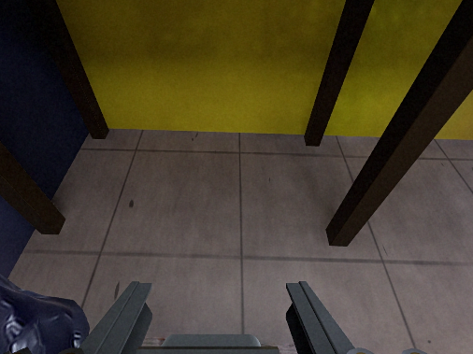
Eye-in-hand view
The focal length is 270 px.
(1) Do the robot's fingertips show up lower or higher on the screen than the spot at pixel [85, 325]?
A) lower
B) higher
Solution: B
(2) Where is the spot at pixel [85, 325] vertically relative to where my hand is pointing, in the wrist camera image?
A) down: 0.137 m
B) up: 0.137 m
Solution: A
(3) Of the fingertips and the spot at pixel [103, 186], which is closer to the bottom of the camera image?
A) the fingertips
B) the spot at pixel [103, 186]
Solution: A
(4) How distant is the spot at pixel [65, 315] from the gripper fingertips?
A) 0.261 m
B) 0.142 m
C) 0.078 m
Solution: A
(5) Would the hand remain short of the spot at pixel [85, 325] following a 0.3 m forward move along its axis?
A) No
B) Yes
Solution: A
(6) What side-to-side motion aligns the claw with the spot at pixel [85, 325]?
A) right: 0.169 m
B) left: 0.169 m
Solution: B
